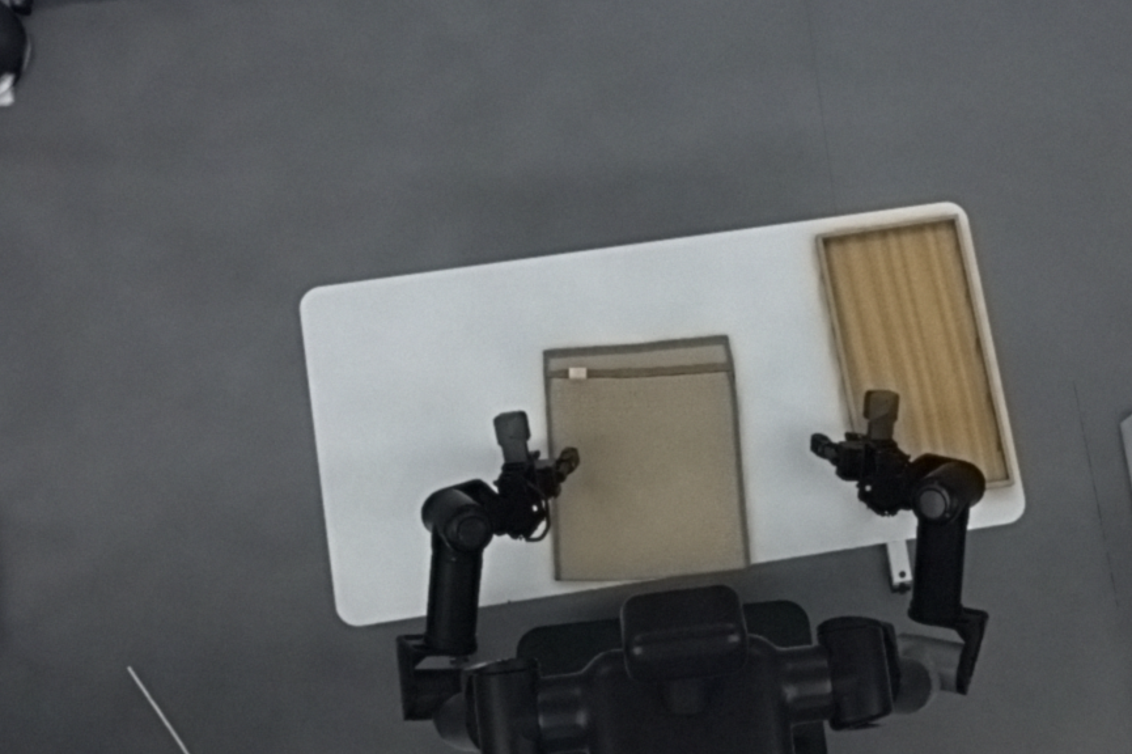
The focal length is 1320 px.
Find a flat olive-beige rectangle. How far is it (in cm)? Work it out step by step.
Pixel: (648, 512)
Opposite edges: (634, 343), (653, 578)
Span in the image = √((653 - 634)² + (578 - 343)²) = 236 px
Actual span ≈ 41.7 cm
Depth = focal length · actual span / span in the image = 1320 · 41.7 / 236 = 233.2 cm
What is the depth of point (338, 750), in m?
2.942
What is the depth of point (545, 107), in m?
3.233
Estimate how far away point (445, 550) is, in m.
1.928
